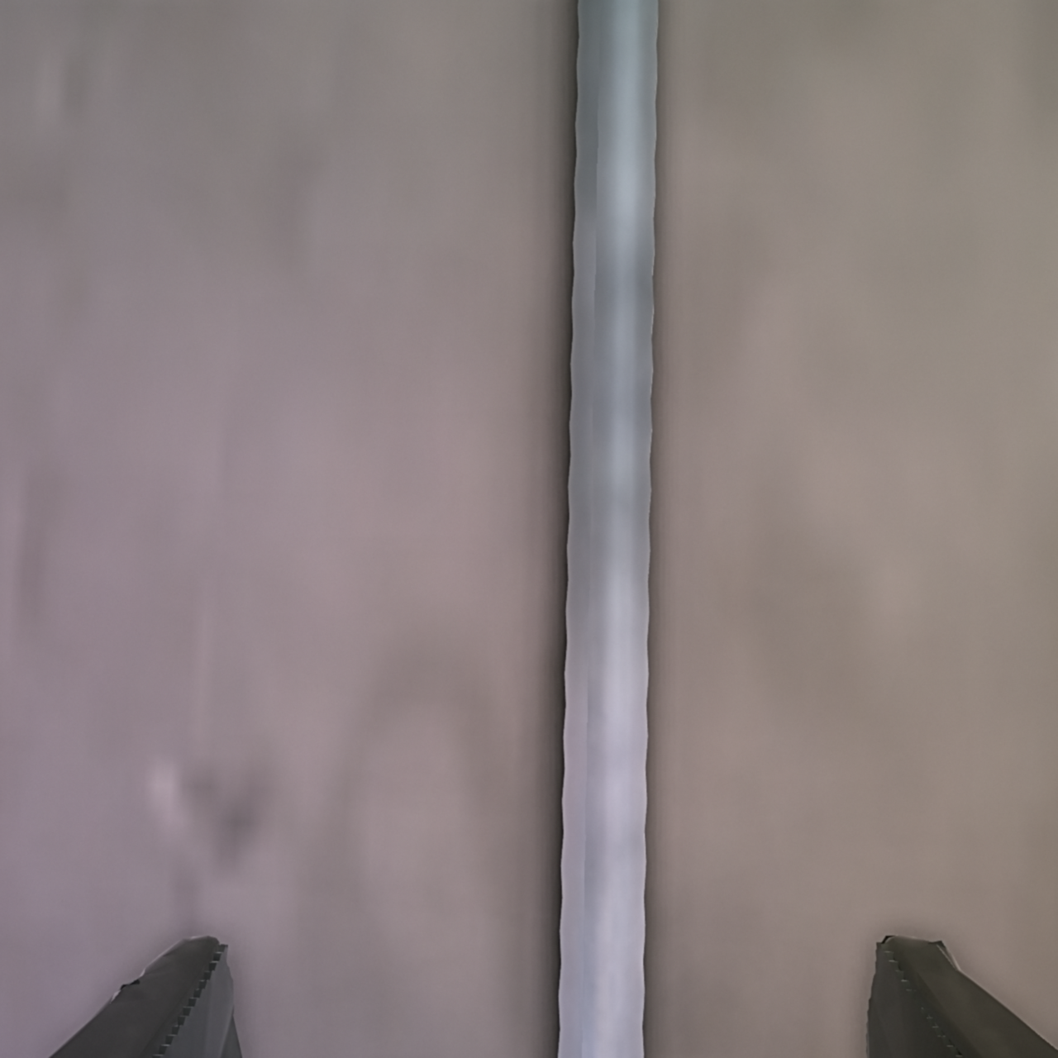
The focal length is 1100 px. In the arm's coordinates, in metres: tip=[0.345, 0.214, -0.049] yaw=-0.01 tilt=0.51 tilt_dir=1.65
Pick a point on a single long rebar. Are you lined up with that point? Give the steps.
Single long rebar: pixel (614, 686)
Spot straight below the gripper: (556, 936)
Gap right in the picture ≈ 0.006 m
Gap up in the picture ≈ 0.025 m
Picture right, in the arm's axes = (cos(yaw), sin(yaw)) = (cos(-0.01), sin(-0.01)) = (1.000, -0.010)
Picture up, in the arm's axes = (-sin(yaw), cos(yaw)) = (0.010, 1.000)
Move = gap right × picture right + gap up × picture up = 0.006 × (1.000, -0.010) + 0.025 × (0.010, 1.000) = (0.006, 0.025) m
Target = tip + move = (0.345, 0.214) + (0.006, 0.025) = (0.351, 0.239) m
Length of the move = √(0.006² + 0.025²) = 0.026 m
Lined up (within 0.02 m)? 0.026 ≥ 0.02, so no
